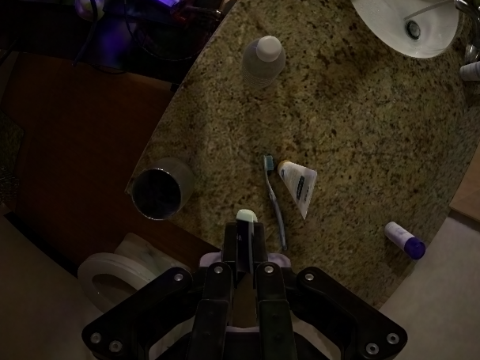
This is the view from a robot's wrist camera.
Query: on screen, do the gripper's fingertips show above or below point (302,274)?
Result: above
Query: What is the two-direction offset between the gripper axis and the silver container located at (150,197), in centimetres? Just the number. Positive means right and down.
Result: (-16.2, 11.3)
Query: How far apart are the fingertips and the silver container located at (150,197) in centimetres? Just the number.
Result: 30.5
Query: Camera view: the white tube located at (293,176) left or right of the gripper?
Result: right
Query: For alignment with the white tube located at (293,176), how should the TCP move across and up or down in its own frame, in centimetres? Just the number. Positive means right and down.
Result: (6.8, 5.5)
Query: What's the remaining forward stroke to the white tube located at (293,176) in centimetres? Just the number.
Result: 19.5
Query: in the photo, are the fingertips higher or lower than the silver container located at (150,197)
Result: lower
